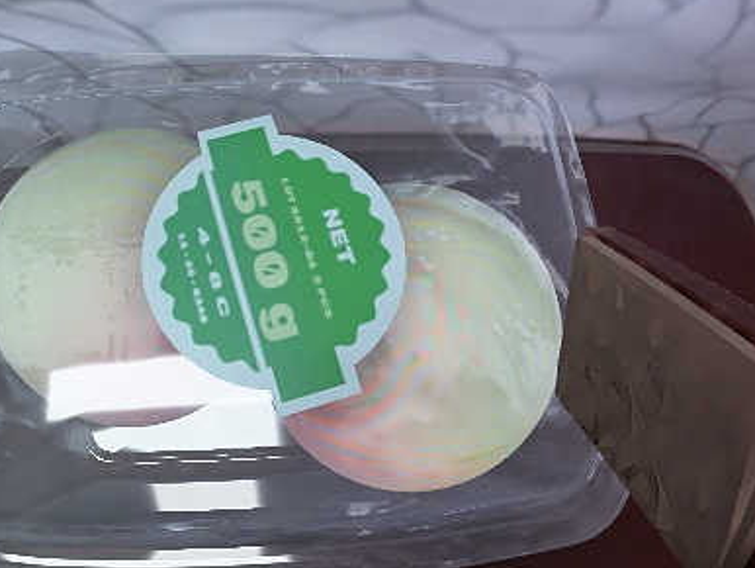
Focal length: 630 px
Relative to the end effector, the spot at (171, 265) falls on the left.
Relative to the end effector, the spot at (376, 324) falls on the right.
Relative to the end effector, the spot at (644, 218) falls on the right.
Distance from the fingertips to the green round label: 0.05 m.
The gripper's remaining advance to be level with the spot at (376, 324) is 0.04 m.
